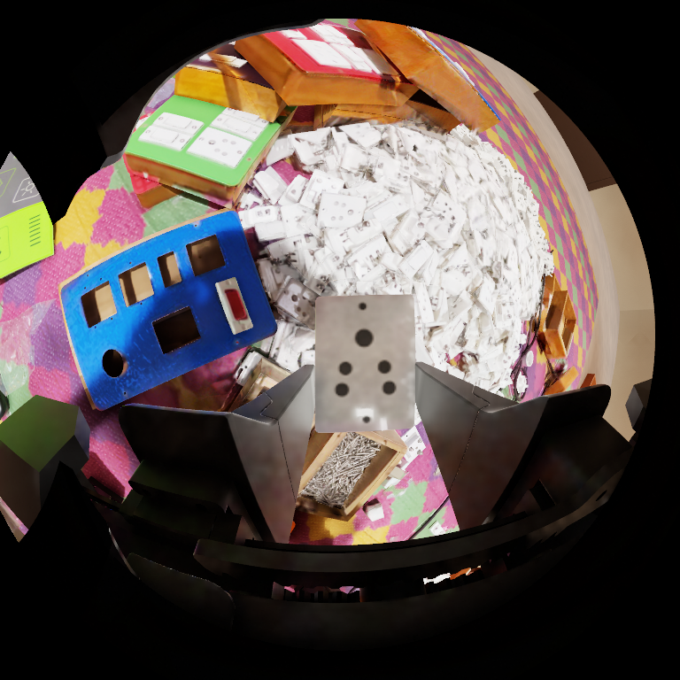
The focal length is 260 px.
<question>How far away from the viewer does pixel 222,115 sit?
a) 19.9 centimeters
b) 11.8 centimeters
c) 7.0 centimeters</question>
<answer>a</answer>
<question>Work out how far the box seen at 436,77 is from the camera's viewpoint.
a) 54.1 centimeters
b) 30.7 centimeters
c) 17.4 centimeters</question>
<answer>c</answer>
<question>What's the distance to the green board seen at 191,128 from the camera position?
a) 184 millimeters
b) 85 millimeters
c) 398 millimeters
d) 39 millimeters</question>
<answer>a</answer>
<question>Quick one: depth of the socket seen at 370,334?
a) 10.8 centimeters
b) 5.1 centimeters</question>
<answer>a</answer>
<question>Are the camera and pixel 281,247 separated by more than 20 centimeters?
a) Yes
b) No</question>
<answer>a</answer>
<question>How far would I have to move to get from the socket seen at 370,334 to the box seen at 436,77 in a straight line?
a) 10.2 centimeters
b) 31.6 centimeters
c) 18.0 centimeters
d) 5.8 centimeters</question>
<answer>b</answer>
